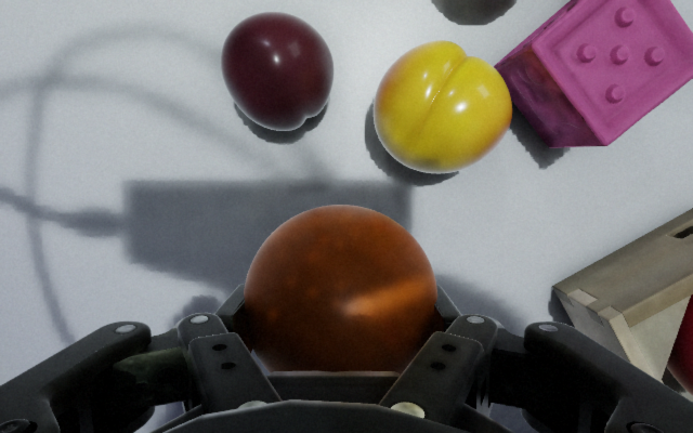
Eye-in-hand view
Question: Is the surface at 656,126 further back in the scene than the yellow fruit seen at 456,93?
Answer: yes

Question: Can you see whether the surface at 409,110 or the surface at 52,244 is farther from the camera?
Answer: the surface at 52,244

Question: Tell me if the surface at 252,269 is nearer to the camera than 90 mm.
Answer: no

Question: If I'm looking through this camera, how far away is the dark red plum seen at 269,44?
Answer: approximately 172 mm

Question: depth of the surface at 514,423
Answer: approximately 249 mm

